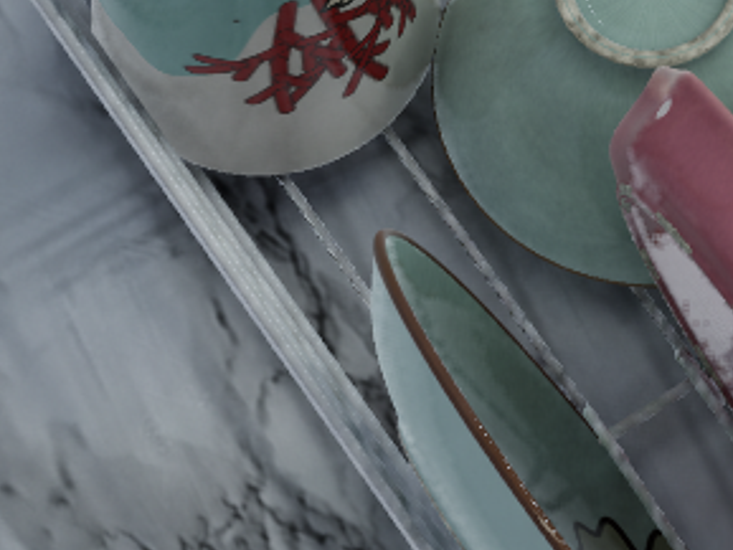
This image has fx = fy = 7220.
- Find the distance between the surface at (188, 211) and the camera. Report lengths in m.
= 1.82
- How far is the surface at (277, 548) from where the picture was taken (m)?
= 1.91
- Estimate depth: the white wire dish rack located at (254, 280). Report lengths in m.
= 1.88
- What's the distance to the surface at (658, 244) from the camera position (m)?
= 1.81
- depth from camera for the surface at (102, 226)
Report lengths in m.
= 1.94
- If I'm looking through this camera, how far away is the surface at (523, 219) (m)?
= 1.89
